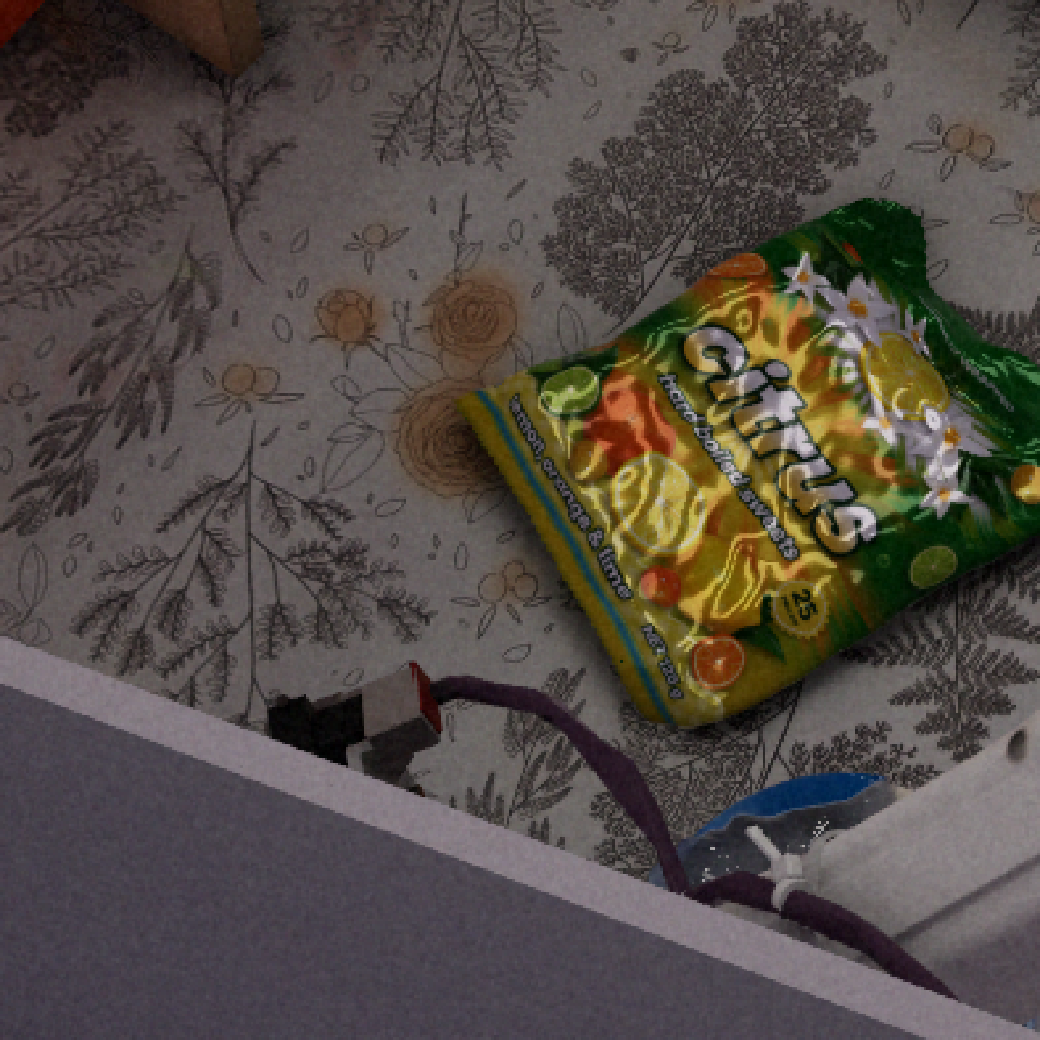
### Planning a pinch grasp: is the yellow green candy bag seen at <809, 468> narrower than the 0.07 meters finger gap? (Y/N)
N

